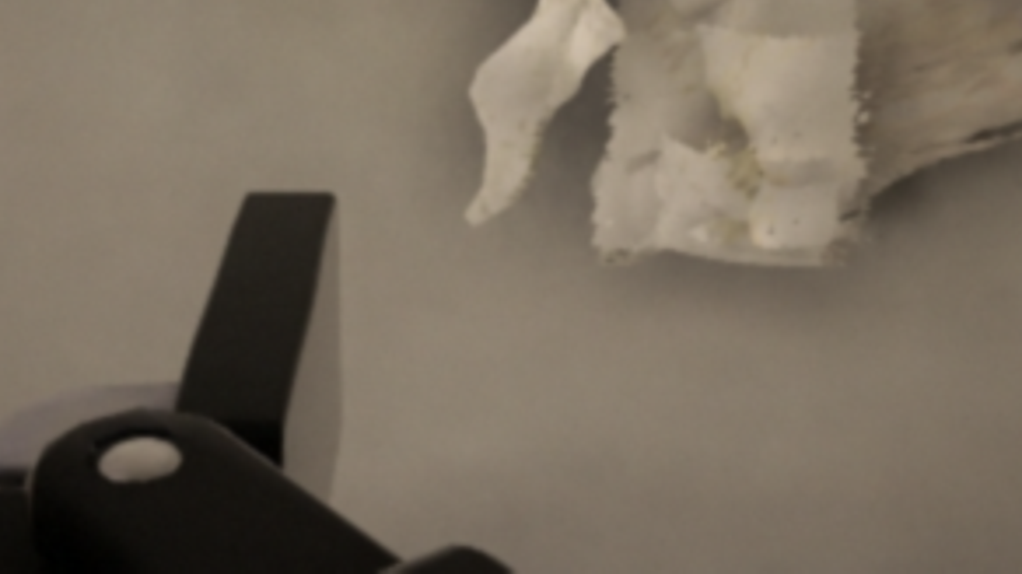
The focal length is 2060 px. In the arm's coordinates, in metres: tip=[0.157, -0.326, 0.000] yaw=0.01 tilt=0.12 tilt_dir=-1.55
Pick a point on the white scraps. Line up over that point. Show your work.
White scraps: at (936, 26)
Going straight down, the gripper lands at: (822, 80)
Gap right in the image ~ 0.013 m
Gap up in the image ~ -0.001 m
Image right, in the arm's axes = (cos(yaw), sin(yaw)) = (cos(0.01), sin(0.01)) = (1.000, 0.010)
Image up, in the arm's axes = (-sin(yaw), cos(yaw)) = (-0.010, 1.000)
Move = gap right * image right + gap up * image up = 0.013 * (1.000, 0.010) + (-0.001) * (-0.010, 1.000) = (0.013, -0.001) m
New position = tip + move = (0.157, -0.326) + (0.013, -0.001) = (0.170, -0.327) m
Length of the move = sqrt(0.013**2 + (-0.001)**2) = 0.013 m
Lined up already (within 0.02 m)? 0.013 < 0.02, so yes
